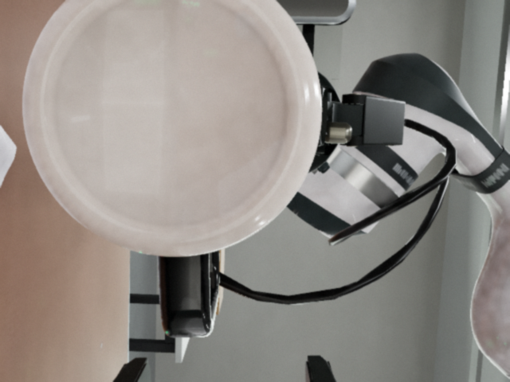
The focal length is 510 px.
* **left-right and up-down from the gripper's centerline to the point at (394, 116):** 8 centimetres right; 9 centimetres up
* **fingertip-to-point at (360, 122) lateral offset:** 6 centimetres right
* **the point at (496, 361) lateral offset from jaws:** 23 centimetres right
* **fingers-to-point at (360, 122) vertical offset, gripper frame:** 8 centimetres up
